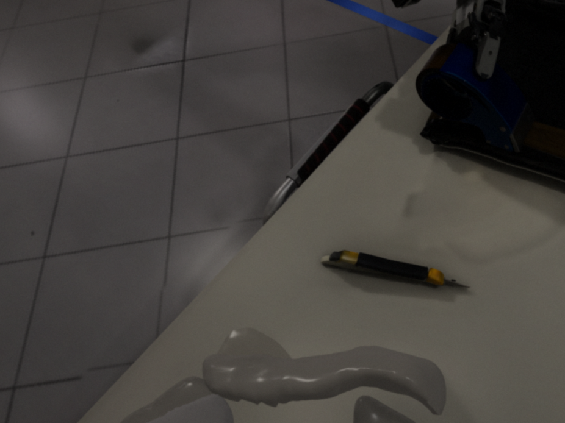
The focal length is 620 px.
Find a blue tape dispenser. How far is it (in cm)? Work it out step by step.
Position in the image: (511, 116)
Edge pixels: (468, 123), (500, 67)
Apparent size = √((500 − 468)² + (123 − 67)²) = 64 px
True size ≈ 8.0 cm
Depth = focal length × true size / apparent size = 620 × 8.0 / 64 = 77.5 cm
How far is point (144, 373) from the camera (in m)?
0.73
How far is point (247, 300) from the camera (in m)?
0.76
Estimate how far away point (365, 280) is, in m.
0.76
